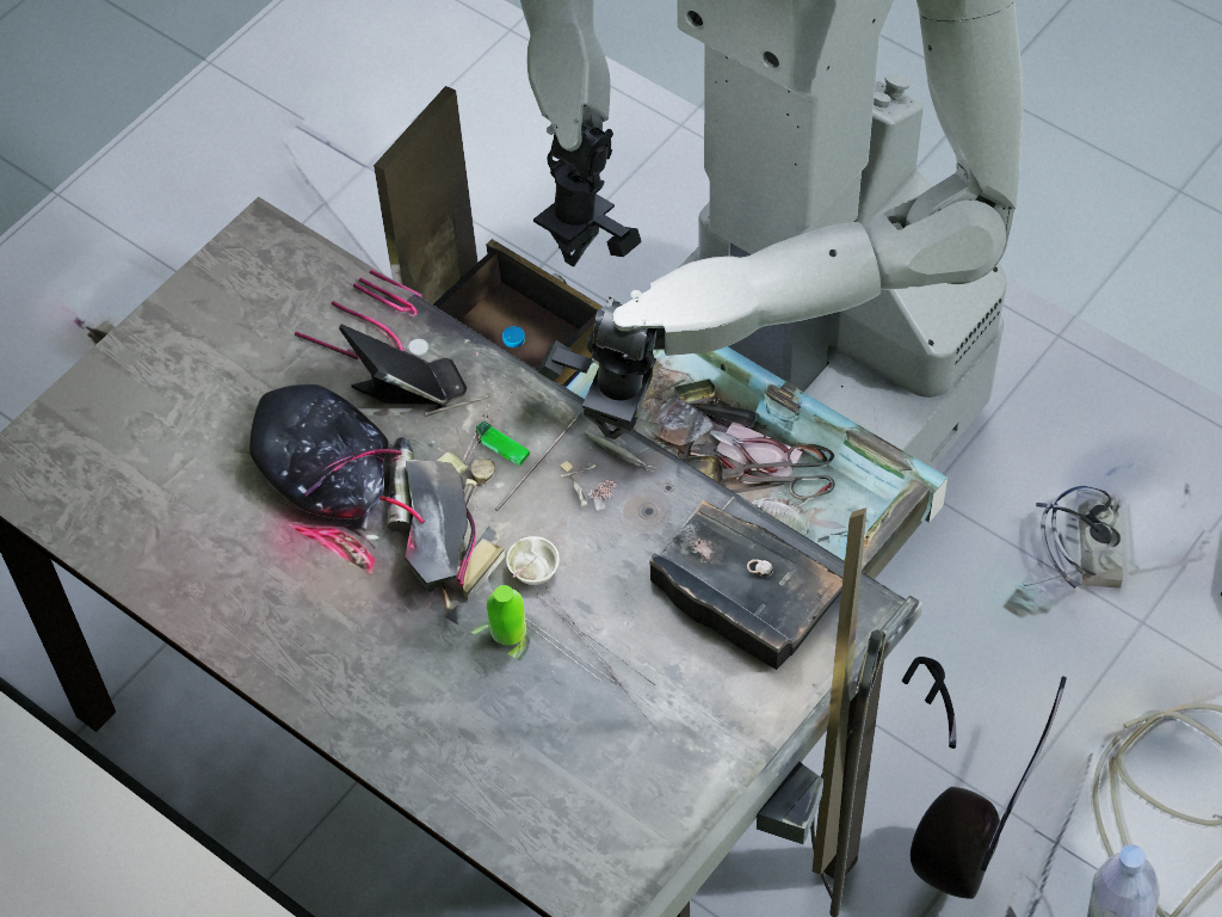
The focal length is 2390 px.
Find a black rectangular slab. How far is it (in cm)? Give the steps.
Position in the image: (709, 601)
Endpoints: (673, 538), (813, 628)
Apparent size = √((813 − 673)² + (628 − 538)²) = 166 px
Actual size ≈ 22.4 cm
Distance = focal length × actual size ÷ apparent size = 2390 × 22.4 ÷ 166 = 322.5 cm
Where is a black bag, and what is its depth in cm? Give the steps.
Position in the image: (313, 418)
Endpoints: (249, 442), (384, 458)
Apparent size = √((384 − 249)² + (458 − 442)²) = 136 px
Actual size ≈ 18.0 cm
Distance = focal length × actual size ÷ apparent size = 2390 × 18.0 ÷ 136 = 316.3 cm
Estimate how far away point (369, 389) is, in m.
3.243
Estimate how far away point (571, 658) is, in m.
3.007
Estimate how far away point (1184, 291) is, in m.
4.177
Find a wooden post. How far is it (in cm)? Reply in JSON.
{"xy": [831, 770], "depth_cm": 303.1}
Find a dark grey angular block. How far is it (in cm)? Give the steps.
Position in the image: (430, 545)
Endpoints: (410, 526), (467, 526)
Apparent size = 467 − 410 = 57 px
Actual size ≈ 7.3 cm
Distance = focal length × actual size ÷ apparent size = 2390 × 7.3 ÷ 57 = 306.1 cm
